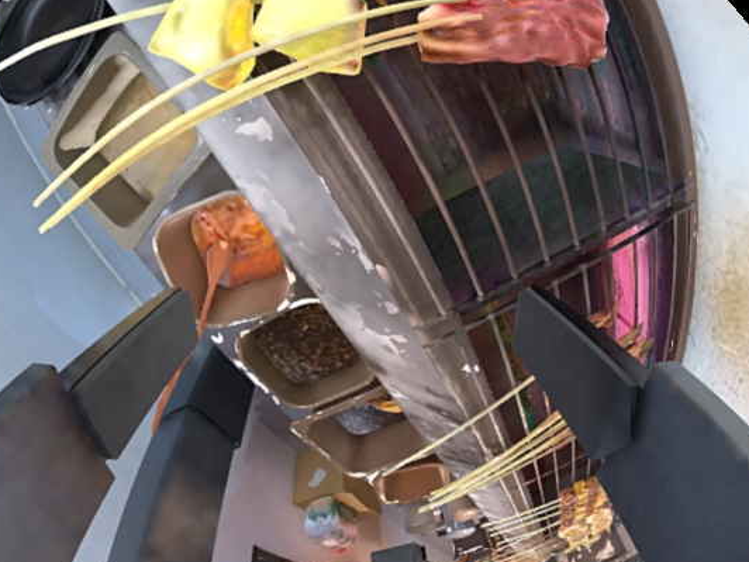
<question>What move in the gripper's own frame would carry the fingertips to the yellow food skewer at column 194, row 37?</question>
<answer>Estimate: 0.06 m to the left, 0.09 m up and 0.04 m forward.</answer>
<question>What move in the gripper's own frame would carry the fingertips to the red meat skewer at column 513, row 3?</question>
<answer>Estimate: 0.06 m to the right, 0.10 m up and 0.04 m forward.</answer>
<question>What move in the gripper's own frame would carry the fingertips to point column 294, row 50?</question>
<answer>Estimate: 0.02 m to the left, 0.08 m up and 0.05 m forward.</answer>
